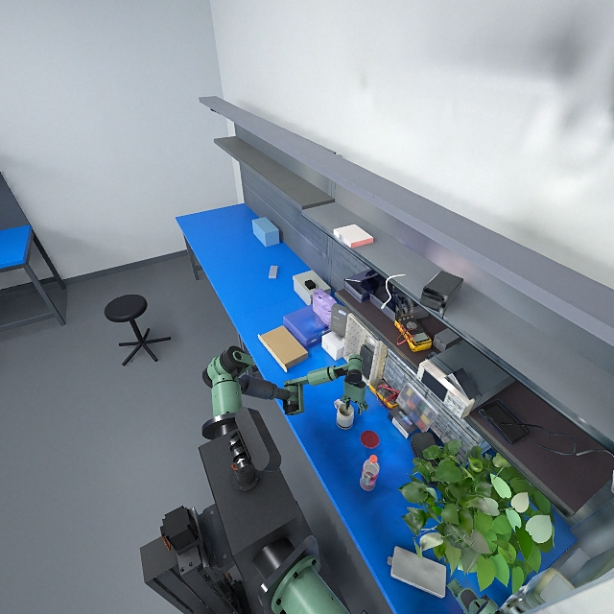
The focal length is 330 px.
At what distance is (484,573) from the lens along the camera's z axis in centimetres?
104.6

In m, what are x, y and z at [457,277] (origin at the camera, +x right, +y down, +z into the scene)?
(0.572, -0.112, 1.276)

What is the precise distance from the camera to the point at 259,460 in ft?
2.263

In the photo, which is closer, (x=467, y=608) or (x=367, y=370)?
(x=467, y=608)

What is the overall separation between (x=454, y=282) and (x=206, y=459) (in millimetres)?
1019

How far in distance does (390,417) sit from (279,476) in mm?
960

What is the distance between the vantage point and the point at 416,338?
1386 millimetres

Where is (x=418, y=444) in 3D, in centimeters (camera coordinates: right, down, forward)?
(49.8, 61.3, 149.2)

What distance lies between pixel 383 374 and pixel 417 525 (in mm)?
753

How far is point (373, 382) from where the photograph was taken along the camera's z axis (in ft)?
5.873

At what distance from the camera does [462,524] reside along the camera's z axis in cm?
111.1

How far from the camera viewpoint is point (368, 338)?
1.808 m

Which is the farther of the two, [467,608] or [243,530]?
[467,608]

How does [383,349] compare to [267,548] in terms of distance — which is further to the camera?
[383,349]

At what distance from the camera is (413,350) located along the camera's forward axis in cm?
138.6

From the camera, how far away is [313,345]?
2038mm

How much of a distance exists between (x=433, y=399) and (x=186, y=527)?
1.138 m
